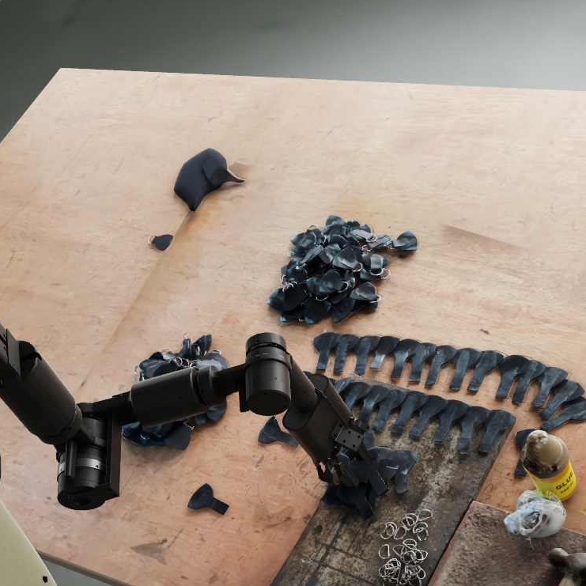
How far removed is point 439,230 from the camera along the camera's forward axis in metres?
2.288

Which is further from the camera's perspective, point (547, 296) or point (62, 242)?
point (62, 242)

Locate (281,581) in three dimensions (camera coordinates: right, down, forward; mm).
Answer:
(-17, 449, 1905)

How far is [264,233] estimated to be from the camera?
2472mm

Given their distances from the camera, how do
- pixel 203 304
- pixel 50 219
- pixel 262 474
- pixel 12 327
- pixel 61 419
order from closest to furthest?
pixel 61 419
pixel 262 474
pixel 203 304
pixel 12 327
pixel 50 219

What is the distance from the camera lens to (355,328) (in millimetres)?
2209

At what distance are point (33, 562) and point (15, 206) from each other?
5.703ft

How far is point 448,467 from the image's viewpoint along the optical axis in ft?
6.310

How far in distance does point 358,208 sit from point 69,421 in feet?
3.206

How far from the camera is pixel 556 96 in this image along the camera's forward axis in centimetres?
240.5

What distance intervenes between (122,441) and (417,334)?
0.580 meters

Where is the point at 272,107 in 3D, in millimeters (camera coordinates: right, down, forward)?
(-47, -420, 2740)

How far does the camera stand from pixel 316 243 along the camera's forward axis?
7.752 feet

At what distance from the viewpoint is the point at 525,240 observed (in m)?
2.189

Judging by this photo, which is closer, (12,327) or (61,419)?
(61,419)

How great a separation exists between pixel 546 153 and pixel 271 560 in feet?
3.069

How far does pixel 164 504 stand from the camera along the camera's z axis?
2.114 m
